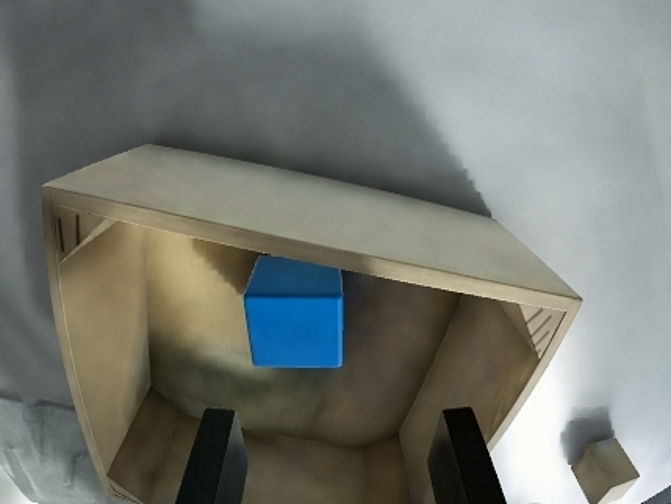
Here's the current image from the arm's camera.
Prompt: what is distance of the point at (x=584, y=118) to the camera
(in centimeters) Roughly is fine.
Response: 12 cm

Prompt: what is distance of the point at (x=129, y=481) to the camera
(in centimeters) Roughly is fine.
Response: 12 cm

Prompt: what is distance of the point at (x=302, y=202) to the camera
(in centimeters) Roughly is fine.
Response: 10 cm

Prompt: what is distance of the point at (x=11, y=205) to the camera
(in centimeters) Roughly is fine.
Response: 13 cm

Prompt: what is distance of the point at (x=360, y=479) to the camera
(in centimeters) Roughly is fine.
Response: 16 cm

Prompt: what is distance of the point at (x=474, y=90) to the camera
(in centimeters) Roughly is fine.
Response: 12 cm

